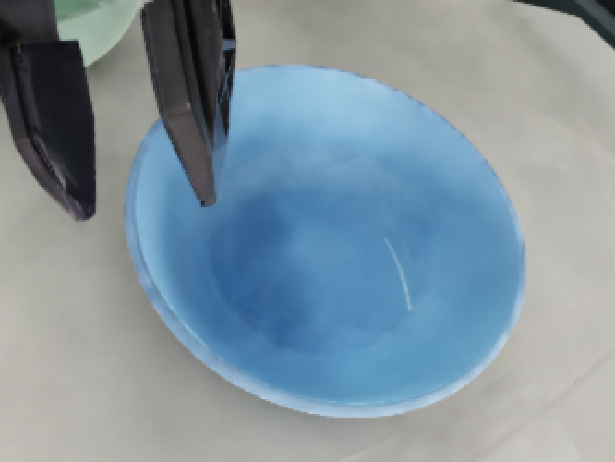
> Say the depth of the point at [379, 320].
16.5 centimeters or so.
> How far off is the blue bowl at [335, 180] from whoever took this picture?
Estimated at 19.2 centimeters.
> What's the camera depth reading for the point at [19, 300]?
The point at [19, 300] sits about 13.8 centimeters away.
